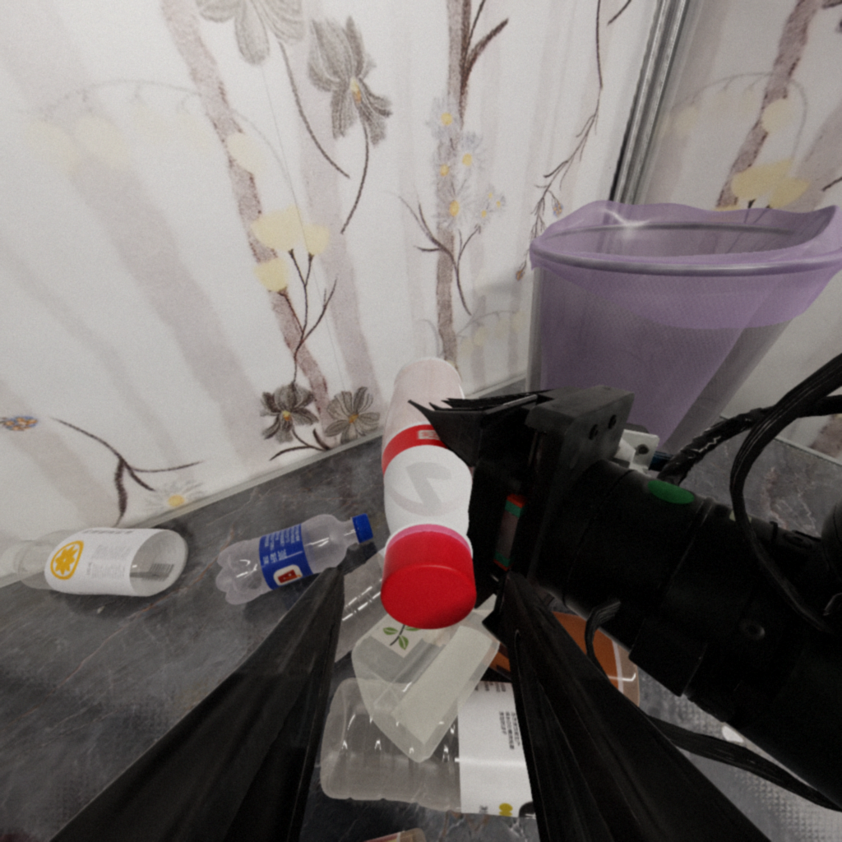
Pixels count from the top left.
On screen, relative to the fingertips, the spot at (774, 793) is lower.
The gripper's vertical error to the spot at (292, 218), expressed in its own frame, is 148 millimeters up.
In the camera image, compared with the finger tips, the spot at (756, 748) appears lower.
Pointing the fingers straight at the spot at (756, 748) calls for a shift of 244 millimeters right and 228 millimeters down.
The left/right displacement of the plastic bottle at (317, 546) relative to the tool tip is 111 millimeters left.
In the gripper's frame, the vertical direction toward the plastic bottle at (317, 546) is down.
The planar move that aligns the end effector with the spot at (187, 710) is 201 millimeters left and 251 millimeters down.
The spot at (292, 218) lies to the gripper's left.
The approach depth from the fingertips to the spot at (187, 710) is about 69 millimeters.
